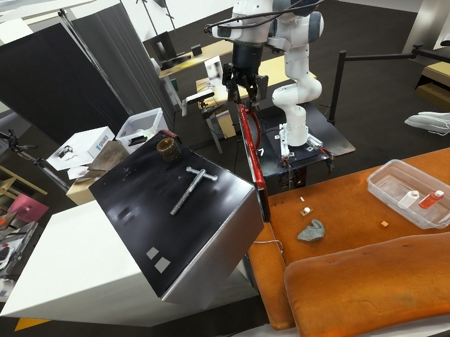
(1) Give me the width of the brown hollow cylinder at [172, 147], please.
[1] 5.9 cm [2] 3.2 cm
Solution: 1
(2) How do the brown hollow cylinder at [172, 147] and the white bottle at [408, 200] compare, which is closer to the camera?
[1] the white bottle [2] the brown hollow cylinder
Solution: 2
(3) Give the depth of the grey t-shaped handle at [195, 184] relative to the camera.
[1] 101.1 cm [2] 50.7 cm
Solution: 2
